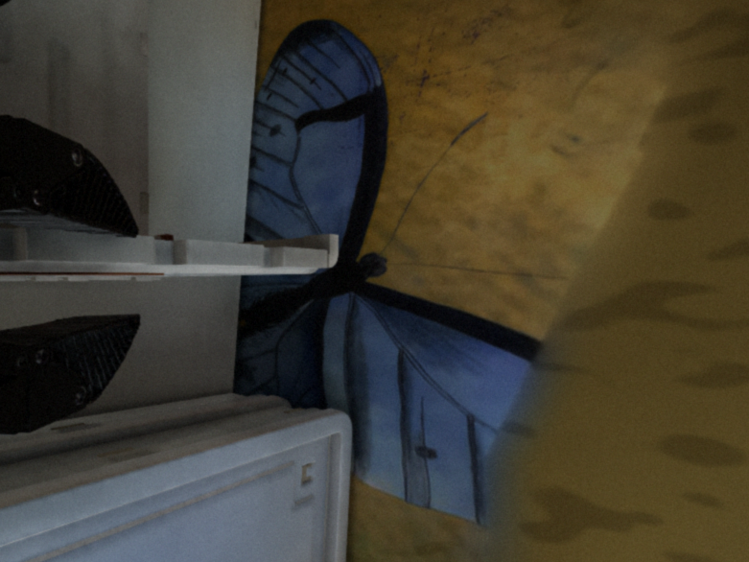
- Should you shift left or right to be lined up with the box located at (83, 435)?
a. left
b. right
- a
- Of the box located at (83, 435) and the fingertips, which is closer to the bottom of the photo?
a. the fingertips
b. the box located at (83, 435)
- b
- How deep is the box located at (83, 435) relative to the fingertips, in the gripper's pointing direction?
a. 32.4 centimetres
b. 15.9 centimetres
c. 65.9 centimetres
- b
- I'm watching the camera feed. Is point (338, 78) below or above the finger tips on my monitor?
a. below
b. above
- b
